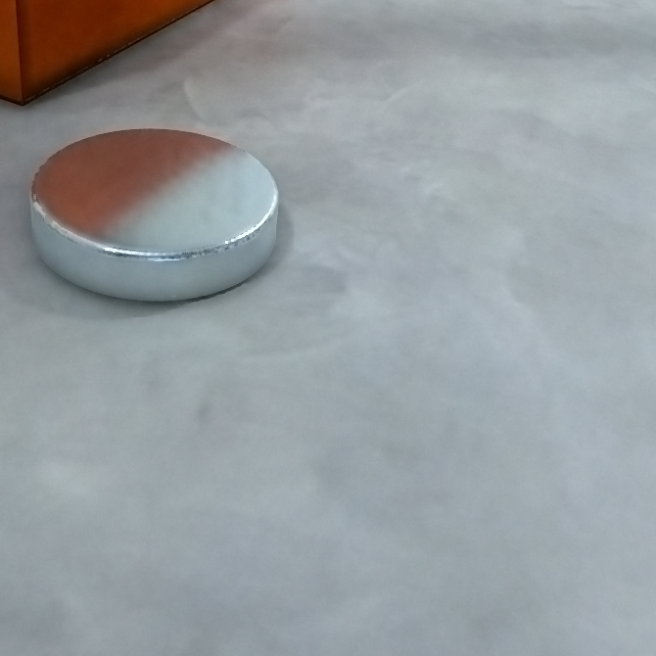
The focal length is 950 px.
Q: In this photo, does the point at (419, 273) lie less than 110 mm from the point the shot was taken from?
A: no
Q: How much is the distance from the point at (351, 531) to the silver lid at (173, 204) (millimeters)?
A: Close to 96 mm.
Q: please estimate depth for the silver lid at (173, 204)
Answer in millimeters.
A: About 233 mm.
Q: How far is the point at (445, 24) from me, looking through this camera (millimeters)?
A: I'd say 389 mm.
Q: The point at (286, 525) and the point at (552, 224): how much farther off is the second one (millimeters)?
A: The point at (552, 224) is 95 mm farther back.
